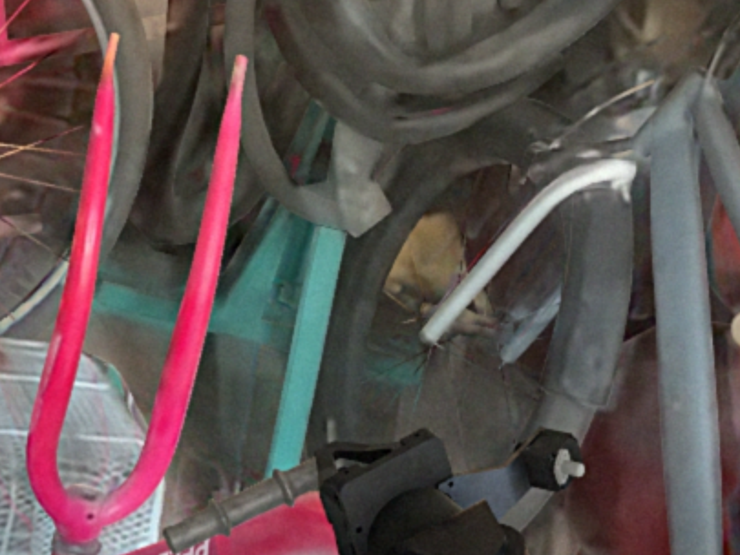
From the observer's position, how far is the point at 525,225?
296.6 centimetres

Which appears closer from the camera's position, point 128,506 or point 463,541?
point 463,541

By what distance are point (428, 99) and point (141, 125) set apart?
29.4 centimetres

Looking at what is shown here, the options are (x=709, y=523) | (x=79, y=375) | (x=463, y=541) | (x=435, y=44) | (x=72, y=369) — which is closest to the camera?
(x=463, y=541)

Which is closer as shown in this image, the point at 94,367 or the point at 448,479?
the point at 448,479

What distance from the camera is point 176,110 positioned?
3.281 metres

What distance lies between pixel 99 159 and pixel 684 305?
2.541 ft

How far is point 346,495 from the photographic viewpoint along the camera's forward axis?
1.696 metres

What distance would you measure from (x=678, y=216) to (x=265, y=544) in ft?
2.956

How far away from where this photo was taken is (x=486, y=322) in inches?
123.77

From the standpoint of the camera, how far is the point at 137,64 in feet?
10.472

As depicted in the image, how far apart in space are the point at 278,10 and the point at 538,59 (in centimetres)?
26.5

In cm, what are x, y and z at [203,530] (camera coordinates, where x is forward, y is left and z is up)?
(177.8, 9.4, -14.3)

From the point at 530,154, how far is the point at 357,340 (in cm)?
36.9

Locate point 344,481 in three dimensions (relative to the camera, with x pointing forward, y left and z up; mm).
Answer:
(1696, 14, -110)

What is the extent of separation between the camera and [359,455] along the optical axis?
5.842ft

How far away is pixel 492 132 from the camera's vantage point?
3109 millimetres

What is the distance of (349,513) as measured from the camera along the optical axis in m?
1.702

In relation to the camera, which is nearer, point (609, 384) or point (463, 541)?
point (463, 541)

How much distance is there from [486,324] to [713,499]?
1.480ft

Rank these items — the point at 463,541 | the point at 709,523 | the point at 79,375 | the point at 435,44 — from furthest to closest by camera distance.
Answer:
1. the point at 435,44
2. the point at 709,523
3. the point at 79,375
4. the point at 463,541

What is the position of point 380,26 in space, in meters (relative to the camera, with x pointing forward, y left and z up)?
(3.075, -0.011, 0.245)

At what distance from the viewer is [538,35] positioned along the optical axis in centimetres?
306.2
